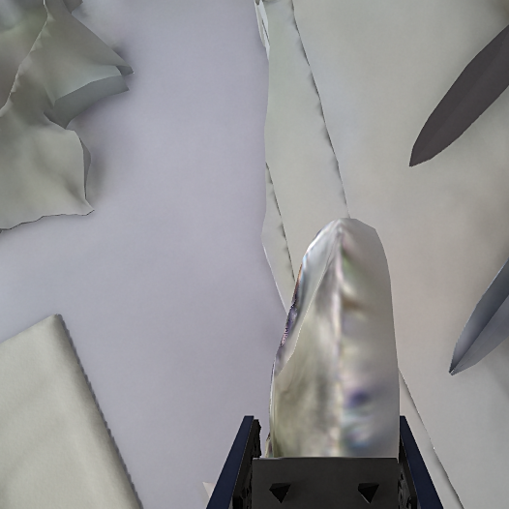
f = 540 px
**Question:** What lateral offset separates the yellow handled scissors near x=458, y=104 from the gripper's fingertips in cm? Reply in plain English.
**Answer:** 7.6 centimeters to the right.

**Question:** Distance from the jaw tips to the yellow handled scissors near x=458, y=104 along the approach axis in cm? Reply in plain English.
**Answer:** Something like 13.6 centimeters.

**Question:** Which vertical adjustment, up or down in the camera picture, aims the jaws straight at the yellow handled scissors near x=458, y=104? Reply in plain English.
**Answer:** Up.

